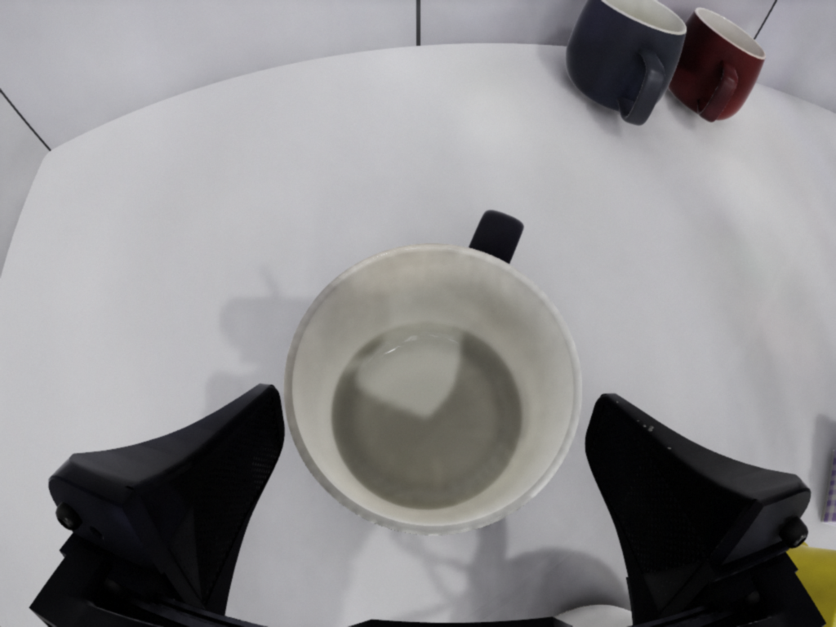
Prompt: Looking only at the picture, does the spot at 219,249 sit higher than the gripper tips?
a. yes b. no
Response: a

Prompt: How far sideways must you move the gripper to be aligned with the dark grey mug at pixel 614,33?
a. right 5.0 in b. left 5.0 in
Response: a

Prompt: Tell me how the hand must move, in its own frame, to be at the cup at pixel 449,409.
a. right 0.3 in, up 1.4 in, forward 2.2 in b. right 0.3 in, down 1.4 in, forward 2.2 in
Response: b

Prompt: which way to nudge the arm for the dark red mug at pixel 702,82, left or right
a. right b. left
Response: a

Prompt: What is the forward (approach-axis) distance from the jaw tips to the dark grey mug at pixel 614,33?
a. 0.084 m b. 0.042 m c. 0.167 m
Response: c

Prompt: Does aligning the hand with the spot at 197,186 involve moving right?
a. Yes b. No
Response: b

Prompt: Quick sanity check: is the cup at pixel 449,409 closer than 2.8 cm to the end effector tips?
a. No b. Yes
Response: a

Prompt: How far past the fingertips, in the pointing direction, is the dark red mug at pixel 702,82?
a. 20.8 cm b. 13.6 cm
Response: a

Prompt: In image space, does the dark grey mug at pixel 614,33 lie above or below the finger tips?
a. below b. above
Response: b

